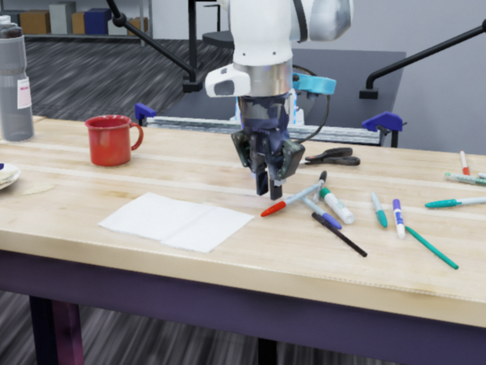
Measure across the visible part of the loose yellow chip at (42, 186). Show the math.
Physical size: about 5.4 cm
Edge pixels: (25, 190), (55, 184)
Apparent size = sqrt((55 - 25)^2 + (190 - 184)^2) = 31 px
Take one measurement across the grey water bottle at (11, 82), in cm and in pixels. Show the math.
Physical size: about 22.0 cm
Edge pixels: (6, 38), (18, 142)
Apparent size = sqrt((18 - 6)^2 + (142 - 38)^2) = 105 px
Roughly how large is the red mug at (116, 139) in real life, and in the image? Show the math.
Physical size: about 11.2 cm
Edge pixels: (88, 144), (143, 135)
Apparent size = sqrt((143 - 88)^2 + (144 - 135)^2) = 56 px
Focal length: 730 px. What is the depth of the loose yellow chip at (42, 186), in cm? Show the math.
Depth = focal length * physical size / apparent size = 730 * 5.4 / 31 = 127.2 cm
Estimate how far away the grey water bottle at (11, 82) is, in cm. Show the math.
Depth = focal length * physical size / apparent size = 730 * 22.0 / 105 = 153.0 cm
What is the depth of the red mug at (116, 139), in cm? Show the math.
Depth = focal length * physical size / apparent size = 730 * 11.2 / 56 = 146.0 cm
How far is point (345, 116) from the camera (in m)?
1.85
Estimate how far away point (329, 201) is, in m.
1.18
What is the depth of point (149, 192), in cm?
127.8
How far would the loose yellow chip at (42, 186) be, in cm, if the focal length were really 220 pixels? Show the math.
Depth = focal length * physical size / apparent size = 220 * 5.4 / 31 = 38.3 cm
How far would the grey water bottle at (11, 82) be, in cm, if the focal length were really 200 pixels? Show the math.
Depth = focal length * physical size / apparent size = 200 * 22.0 / 105 = 41.9 cm
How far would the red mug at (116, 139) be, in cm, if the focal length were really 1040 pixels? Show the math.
Depth = focal length * physical size / apparent size = 1040 * 11.2 / 56 = 208.0 cm
